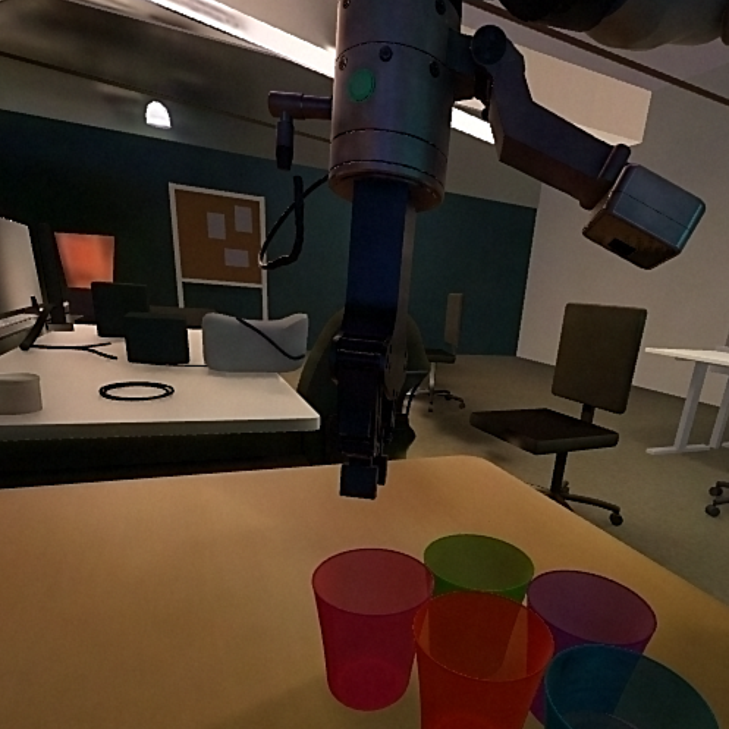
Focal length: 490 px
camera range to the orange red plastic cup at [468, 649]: 10.2 inches
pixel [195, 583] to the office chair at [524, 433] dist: 66.8 inches
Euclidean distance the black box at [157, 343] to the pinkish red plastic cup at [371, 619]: 54.2 inches
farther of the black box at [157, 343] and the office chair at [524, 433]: The office chair
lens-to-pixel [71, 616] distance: 14.1 inches
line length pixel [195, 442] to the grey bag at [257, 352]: 14.6 inches
